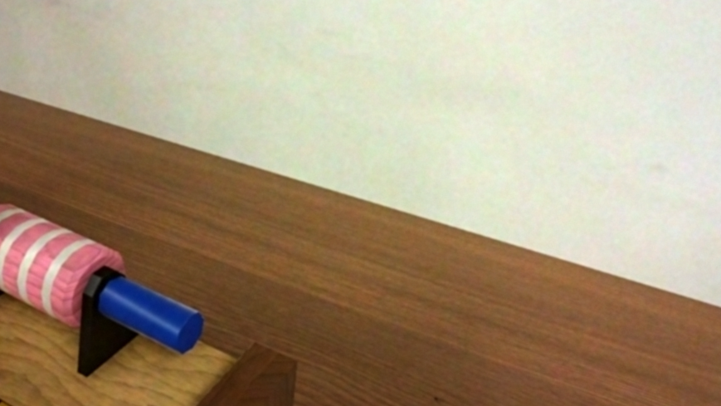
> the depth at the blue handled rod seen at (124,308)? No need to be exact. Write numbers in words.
twenty-one centimetres
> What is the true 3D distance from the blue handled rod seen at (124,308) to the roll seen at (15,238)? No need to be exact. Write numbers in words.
five centimetres
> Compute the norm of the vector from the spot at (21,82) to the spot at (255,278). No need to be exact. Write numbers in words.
forty-two centimetres
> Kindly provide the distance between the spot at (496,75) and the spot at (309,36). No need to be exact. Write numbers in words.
fifteen centimetres
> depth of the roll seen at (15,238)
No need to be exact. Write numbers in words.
twenty-two centimetres
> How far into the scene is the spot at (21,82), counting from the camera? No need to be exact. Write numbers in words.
sixty-nine centimetres
